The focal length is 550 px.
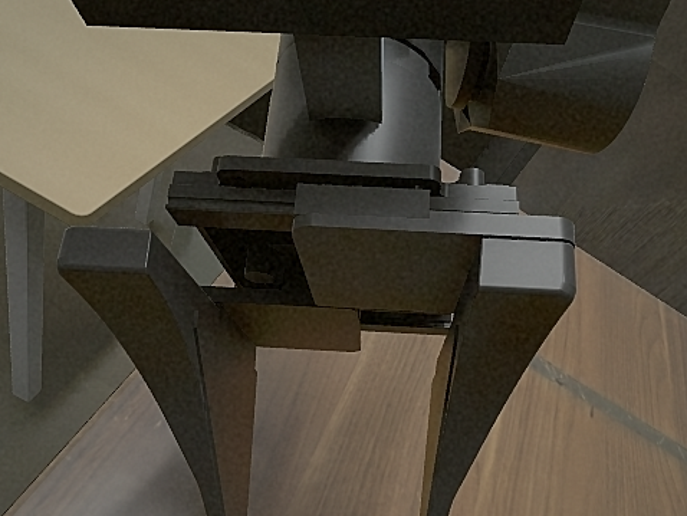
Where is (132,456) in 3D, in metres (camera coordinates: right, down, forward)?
(-0.103, 0.098, 0.267)

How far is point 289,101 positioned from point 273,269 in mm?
49

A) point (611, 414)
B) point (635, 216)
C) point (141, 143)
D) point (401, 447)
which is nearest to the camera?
point (401, 447)

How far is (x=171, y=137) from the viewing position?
0.859 meters

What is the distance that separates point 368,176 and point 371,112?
0.037 metres

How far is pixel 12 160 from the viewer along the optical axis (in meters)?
0.706

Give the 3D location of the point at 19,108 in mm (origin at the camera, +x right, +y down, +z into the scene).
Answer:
(-420, -190, 773)

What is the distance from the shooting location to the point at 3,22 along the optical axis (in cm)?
88.5

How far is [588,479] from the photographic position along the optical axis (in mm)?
372

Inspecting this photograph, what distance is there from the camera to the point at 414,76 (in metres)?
0.168

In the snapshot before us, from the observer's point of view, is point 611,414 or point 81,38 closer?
point 611,414

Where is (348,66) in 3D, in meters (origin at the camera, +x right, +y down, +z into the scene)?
(0.002, -0.045, 0.138)

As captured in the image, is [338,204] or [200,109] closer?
[338,204]

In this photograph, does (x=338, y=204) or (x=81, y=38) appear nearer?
(x=338, y=204)

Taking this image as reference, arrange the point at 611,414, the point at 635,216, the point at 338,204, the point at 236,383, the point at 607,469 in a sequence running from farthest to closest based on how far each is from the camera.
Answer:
the point at 635,216 > the point at 611,414 > the point at 607,469 > the point at 236,383 > the point at 338,204

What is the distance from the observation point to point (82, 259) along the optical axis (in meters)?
0.118

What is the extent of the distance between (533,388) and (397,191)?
1.139 feet

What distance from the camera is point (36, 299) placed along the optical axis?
3.040ft

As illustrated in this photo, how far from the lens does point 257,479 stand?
11.09 inches

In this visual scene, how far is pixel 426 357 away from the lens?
0.393 meters

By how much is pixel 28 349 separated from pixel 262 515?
2.909 feet

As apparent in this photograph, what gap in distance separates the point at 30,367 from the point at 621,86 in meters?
1.115
